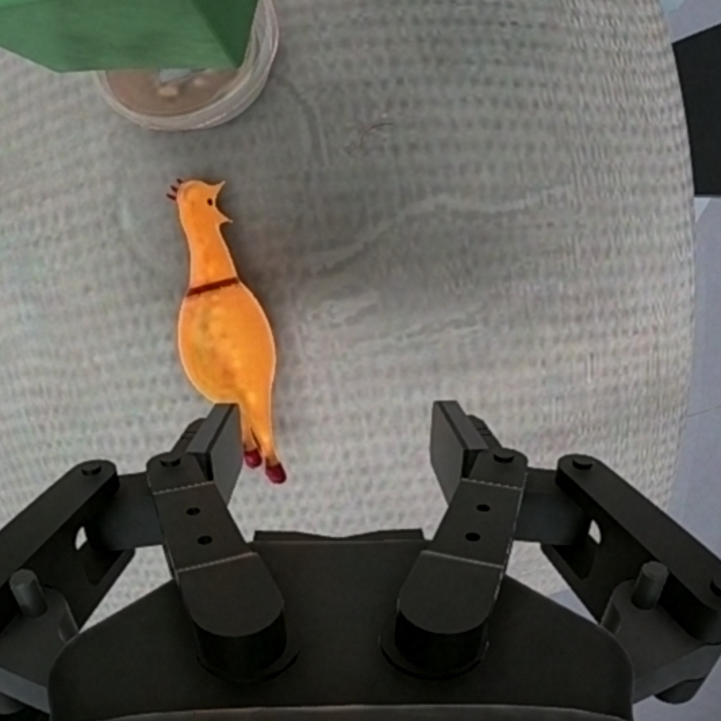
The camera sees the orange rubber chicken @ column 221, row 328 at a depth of 0.204m.
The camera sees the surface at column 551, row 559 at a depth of 0.106m.
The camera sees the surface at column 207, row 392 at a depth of 0.217m.
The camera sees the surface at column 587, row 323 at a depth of 0.258m.
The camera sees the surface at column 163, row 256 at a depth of 0.232m.
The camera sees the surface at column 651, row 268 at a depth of 0.251m.
